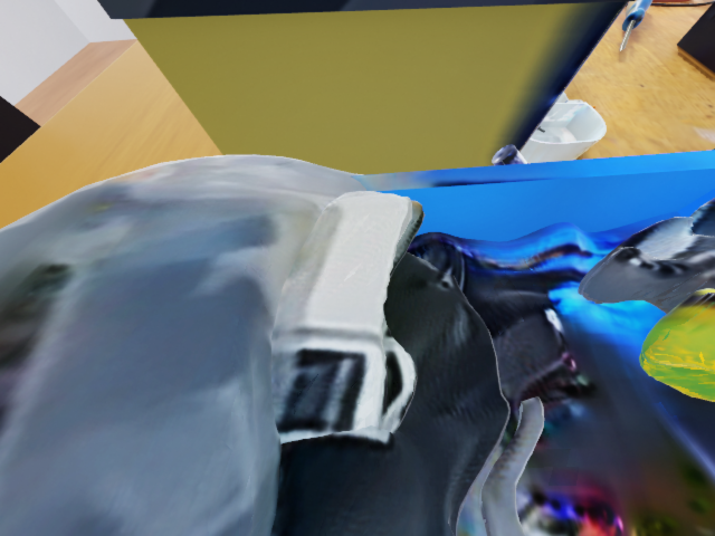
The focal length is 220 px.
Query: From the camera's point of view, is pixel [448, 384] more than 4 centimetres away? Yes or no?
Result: yes
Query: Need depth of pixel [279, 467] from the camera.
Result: about 6.1 centimetres
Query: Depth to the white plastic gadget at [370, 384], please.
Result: about 6.9 centimetres
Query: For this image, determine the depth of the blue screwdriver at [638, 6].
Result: about 30.6 centimetres
